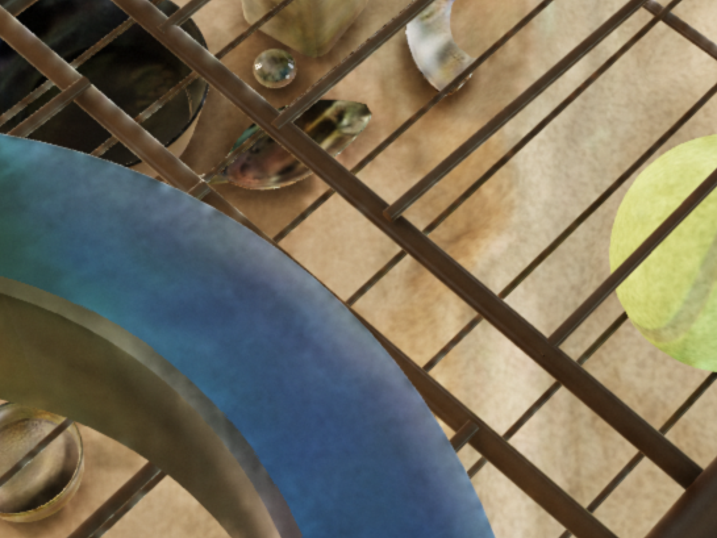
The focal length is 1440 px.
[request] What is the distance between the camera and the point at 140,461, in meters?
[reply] 0.54
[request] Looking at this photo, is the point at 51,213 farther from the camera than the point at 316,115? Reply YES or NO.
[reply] NO
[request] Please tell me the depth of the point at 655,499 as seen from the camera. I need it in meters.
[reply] 0.53
